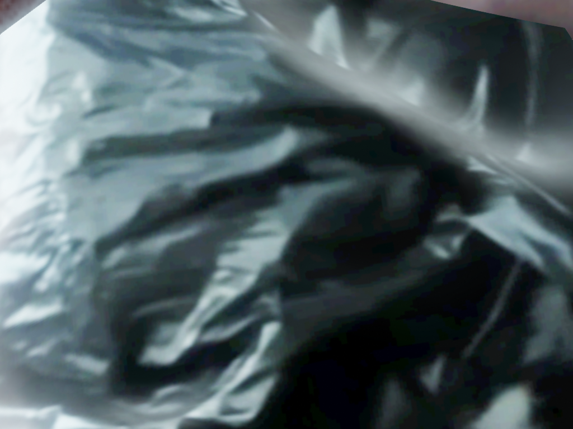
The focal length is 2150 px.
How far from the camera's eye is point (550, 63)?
2.073 ft

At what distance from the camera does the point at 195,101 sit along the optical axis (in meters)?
0.57

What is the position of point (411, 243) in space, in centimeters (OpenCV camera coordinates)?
(3.2, 0.7, 55.7)

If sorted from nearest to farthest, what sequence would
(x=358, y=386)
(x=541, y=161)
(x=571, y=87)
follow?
(x=358, y=386) < (x=541, y=161) < (x=571, y=87)

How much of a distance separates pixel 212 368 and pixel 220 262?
1.12 inches

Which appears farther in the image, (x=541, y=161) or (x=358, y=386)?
(x=541, y=161)

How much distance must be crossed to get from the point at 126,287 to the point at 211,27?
0.252 ft

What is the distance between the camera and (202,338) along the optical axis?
553mm

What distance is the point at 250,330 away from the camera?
21.54 inches

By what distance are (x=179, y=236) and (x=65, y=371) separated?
0.158 feet

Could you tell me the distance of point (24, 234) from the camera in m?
0.58

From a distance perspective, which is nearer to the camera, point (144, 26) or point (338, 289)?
point (338, 289)

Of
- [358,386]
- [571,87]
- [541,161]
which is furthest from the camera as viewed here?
[571,87]

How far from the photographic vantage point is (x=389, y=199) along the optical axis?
56.0 cm

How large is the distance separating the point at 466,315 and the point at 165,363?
8.0 centimetres

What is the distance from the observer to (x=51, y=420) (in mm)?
557

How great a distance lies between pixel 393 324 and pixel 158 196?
0.237ft

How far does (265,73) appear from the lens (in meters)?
0.57

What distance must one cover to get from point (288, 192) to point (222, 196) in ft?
0.06

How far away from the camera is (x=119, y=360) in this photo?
563 millimetres

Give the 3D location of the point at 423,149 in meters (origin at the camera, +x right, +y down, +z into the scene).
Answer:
(0.036, -0.017, 0.567)

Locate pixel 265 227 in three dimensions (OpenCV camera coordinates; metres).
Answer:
(-0.005, 0.003, 0.561)

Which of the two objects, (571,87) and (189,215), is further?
(571,87)
